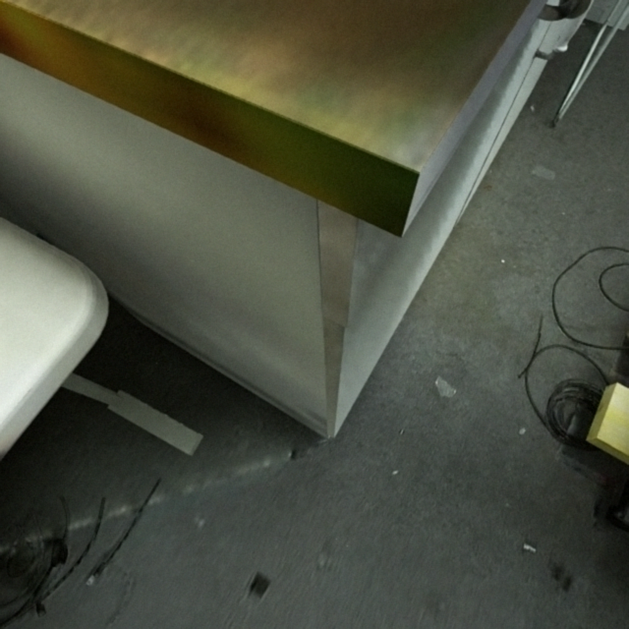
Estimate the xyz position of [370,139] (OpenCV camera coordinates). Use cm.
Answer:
(1.4, -4.6, 10.3)

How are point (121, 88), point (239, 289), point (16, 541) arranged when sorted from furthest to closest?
point (16, 541) → point (239, 289) → point (121, 88)

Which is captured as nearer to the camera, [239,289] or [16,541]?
[239,289]

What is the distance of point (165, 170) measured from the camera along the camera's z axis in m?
0.207

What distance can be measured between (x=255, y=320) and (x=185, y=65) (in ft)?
0.866

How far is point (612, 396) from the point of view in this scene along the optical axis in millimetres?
826

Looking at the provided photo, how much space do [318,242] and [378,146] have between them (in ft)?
0.268

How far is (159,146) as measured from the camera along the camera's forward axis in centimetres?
18.9

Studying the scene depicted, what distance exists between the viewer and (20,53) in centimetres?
15.9

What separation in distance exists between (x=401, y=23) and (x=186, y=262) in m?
0.254

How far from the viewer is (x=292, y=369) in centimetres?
46.1

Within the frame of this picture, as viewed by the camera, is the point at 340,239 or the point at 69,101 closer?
the point at 340,239

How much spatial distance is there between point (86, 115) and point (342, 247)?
15.2 cm

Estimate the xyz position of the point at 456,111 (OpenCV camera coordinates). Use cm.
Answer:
(3.8, -5.4, 10.6)

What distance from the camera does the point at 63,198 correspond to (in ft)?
1.243

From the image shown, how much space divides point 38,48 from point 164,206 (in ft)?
0.356

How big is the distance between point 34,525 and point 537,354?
1.237m

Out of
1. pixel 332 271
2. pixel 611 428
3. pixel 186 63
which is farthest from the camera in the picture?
pixel 611 428

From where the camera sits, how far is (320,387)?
1.512ft

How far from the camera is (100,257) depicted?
550 mm

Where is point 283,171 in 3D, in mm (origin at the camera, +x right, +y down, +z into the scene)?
(-10, -46, 128)

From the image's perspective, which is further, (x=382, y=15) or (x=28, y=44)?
(x=28, y=44)

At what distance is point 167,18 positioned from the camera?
12.7 centimetres
